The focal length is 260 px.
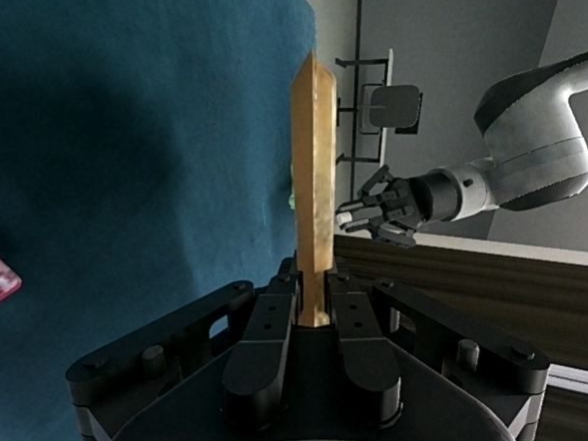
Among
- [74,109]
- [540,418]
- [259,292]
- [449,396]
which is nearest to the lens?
[449,396]

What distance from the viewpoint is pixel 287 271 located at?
134mm

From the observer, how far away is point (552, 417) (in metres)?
0.54

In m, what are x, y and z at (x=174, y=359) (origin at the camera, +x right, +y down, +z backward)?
(-0.035, 0.042, -0.084)

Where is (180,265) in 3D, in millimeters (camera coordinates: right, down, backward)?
(-89, 36, -222)

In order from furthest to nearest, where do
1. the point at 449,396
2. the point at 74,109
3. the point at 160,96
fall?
the point at 160,96 → the point at 74,109 → the point at 449,396

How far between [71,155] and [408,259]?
104.1cm

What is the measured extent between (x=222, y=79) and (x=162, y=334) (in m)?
0.23

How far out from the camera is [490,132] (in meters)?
0.33

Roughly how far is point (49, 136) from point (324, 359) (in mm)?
159

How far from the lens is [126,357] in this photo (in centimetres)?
7.6

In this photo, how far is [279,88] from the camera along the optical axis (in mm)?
346

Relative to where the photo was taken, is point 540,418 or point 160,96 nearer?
point 160,96

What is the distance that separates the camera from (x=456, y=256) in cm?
96.8

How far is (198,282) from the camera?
24.4 cm

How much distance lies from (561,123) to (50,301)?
492mm

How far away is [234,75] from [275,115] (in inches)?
3.75

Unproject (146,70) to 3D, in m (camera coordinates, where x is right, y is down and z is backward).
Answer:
(-0.092, -0.096, -0.174)

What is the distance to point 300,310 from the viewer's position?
0.13m

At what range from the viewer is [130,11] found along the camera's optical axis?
6.31 inches

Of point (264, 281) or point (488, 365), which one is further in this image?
point (264, 281)

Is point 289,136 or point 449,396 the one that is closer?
point 449,396

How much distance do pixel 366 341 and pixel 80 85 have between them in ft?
0.59
